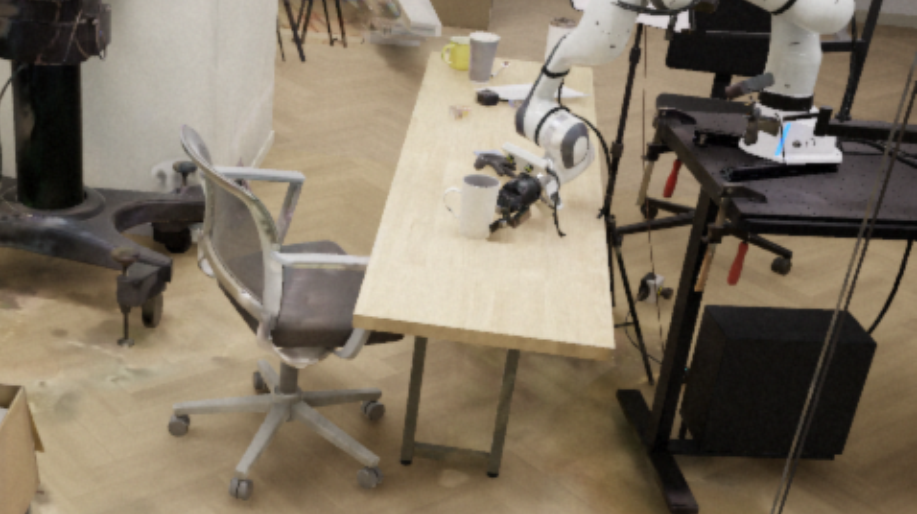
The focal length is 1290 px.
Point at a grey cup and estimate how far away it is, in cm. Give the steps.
Location: (488, 41)
Opposite edges: (481, 83), (484, 32)
Span in the image = sqrt((484 - 481)^2 + (83 - 32)^2) = 51 px
Actual span: about 15.6 cm
Distance from the camera = focal length * actual span / span in the image = 1290 * 15.6 / 51 = 394.6 cm
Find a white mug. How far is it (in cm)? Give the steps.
Location: (478, 213)
Opposite edges: (461, 235), (475, 174)
Span in the image = sqrt((475 - 461)^2 + (235 - 174)^2) = 63 px
Actual span: about 13.9 cm
Distance from the camera = focal length * actual span / span in the image = 1290 * 13.9 / 63 = 284.6 cm
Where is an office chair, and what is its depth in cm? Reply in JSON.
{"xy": [242, 236], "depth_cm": 291.4}
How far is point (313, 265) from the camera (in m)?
2.789
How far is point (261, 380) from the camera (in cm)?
357.3
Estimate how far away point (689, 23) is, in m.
3.426
